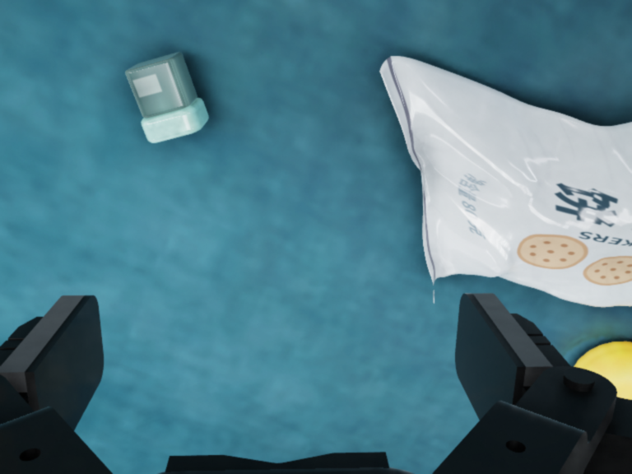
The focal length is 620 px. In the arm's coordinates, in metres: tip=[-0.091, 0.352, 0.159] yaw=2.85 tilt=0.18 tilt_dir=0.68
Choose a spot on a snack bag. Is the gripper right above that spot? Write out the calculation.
Snack bag: at (505, 216)
Spot straight below the gripper: (316, 140)
Gap right in the image ≈ 0.083 m
Gap up in the image ≈ -0.022 m
Image right, in the arm's axes = (cos(yaw), sin(yaw)) = (cos(2.85), sin(2.85)) = (-0.958, 0.287)
Image up, in the arm's axes = (-sin(yaw), cos(yaw)) = (-0.287, -0.958)
Move = gap right × image right + gap up × image up = 0.083 × (-0.958, 0.287) + (-0.022) × (-0.287, -0.958) = (-0.073, 0.045) m
Target = tip + move = (-0.091, 0.352) + (-0.073, 0.045) = (-0.164, 0.397) m
Length of the move = √((-0.073)² + 0.045²) = 0.086 m
Lined up (within 0.02 m)? 0.086 ≥ 0.02, so no
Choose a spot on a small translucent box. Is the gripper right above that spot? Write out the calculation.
Small translucent box: at (174, 118)
Spot straight below the gripper: (316, 140)
Gap right in the image ≈ -0.060 m
Gap up in the image ≈ 0.014 m
Image right, in the arm's axes = (cos(yaw), sin(yaw)) = (cos(2.85), sin(2.85)) = (-0.958, 0.287)
Image up, in the arm's axes = (-sin(yaw), cos(yaw)) = (-0.287, -0.958)
Move = gap right × image right + gap up × image up = -0.060 × (-0.958, 0.287) + 0.014 × (-0.287, -0.958) = (0.053, -0.031) m
Target = tip + move = (-0.091, 0.352) + (0.053, -0.031) = (-0.038, 0.321) m
Length of the move = √(0.053² + (-0.031)²) = 0.061 m
Lined up (within 0.02 m)? 0.061 ≥ 0.02, so no
